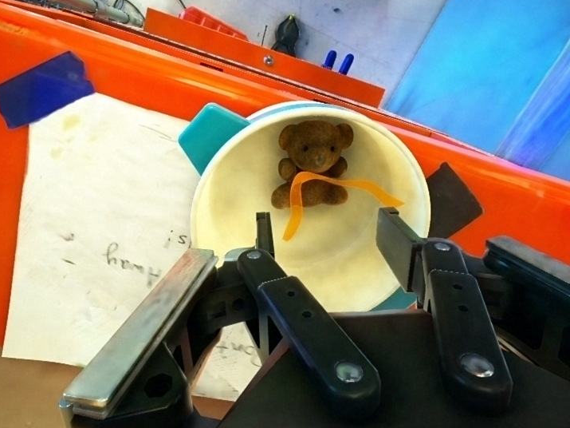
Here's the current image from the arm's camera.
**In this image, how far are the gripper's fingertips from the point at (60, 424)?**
0.311 m

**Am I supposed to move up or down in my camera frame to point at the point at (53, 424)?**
Down

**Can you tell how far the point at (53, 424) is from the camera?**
0.306 m

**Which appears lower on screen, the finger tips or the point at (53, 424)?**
The point at (53, 424)

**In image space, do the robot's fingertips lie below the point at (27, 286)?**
No

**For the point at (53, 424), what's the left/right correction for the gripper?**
0.210 m to the left

